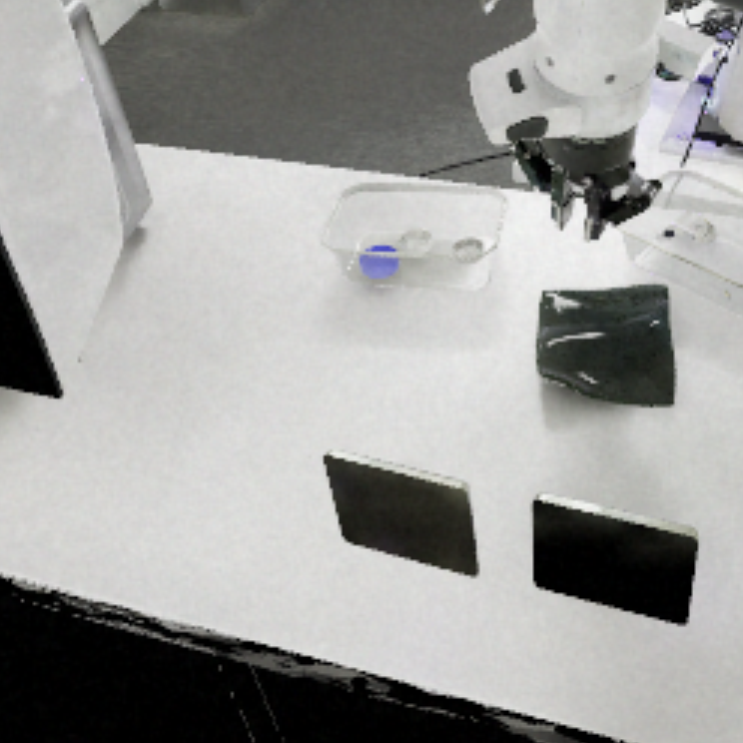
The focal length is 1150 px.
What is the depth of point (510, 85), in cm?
82.0
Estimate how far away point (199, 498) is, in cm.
95.9
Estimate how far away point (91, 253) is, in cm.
71.1
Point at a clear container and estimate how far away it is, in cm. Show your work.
Position in the image: (426, 208)
Opposite edges: (323, 230), (500, 240)
Span in the image = √((500 - 323)² + (240 - 230)²) = 177 px
Real span ≈ 17.8 cm
Depth = focal length · real span / span in the image = 1150 · 17.8 / 177 = 115.6 cm
